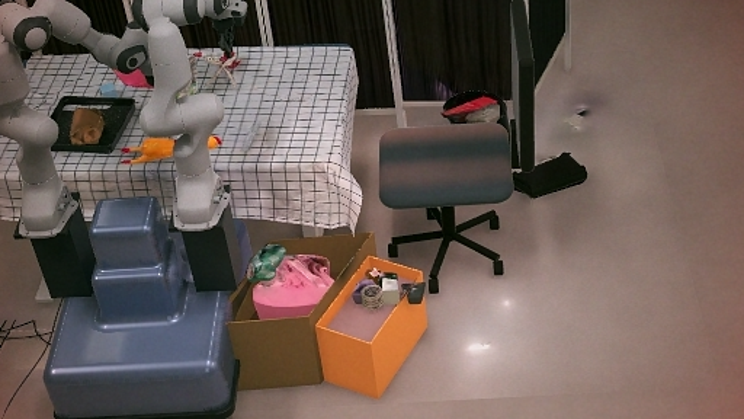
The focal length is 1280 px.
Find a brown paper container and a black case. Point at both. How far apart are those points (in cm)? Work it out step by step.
Brown paper container: pixel (86, 117), depth ≈ 441.0 cm
Black case: pixel (560, 168), depth ≈ 504.1 cm
Difference in the image plane ≈ 173.5 cm
Depth difference = 504.1 − 441.0 = 63.1 cm
Straight-line distance = √(difference in the image plane² + depth difference²) = √(173.5² + 63.1²) = 184.6 cm
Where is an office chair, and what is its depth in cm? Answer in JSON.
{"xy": [477, 170], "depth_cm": 447.0}
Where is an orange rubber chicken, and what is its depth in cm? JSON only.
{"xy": [148, 152], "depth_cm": 426.5}
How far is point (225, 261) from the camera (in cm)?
417.9
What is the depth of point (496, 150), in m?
4.548
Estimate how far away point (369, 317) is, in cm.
429.9
